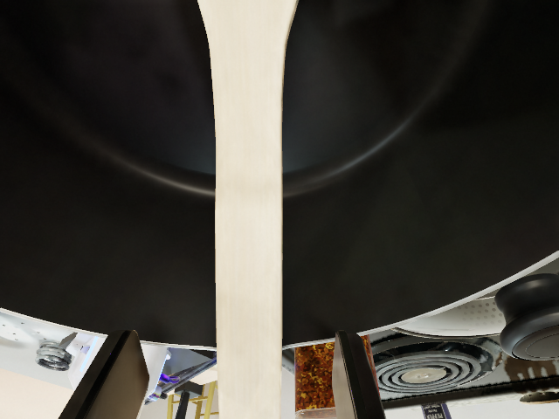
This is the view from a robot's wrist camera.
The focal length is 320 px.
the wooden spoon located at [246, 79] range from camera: 3.4 in.
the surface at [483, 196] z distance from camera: 4.1 in.
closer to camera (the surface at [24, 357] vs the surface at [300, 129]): The surface at [300, 129].
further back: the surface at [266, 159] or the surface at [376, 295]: The surface at [376, 295].
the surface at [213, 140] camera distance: 6.3 in.
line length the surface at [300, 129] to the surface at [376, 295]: 3.3 in.
